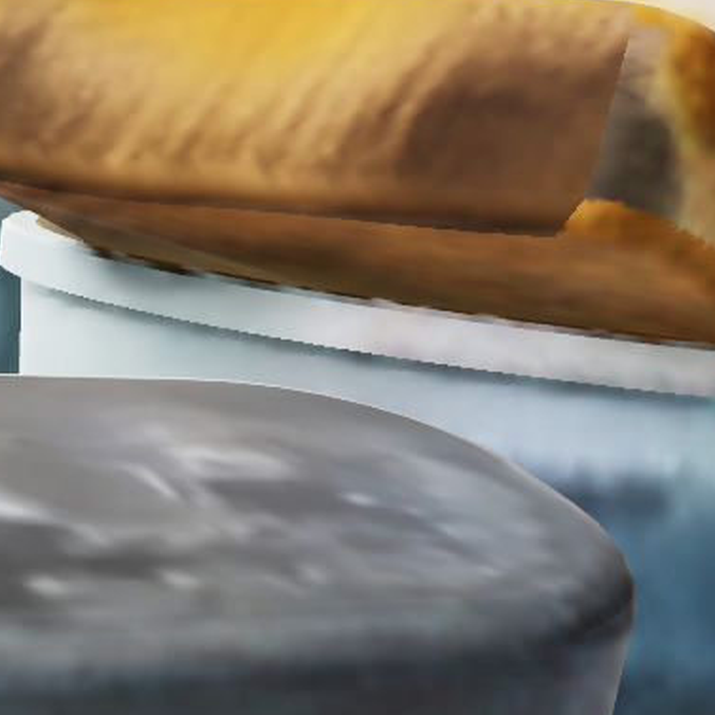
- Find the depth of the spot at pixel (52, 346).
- 262 millimetres.
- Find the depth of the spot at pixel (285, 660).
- 157 millimetres.
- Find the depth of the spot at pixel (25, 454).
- 180 millimetres.
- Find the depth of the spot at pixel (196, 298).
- 238 millimetres.
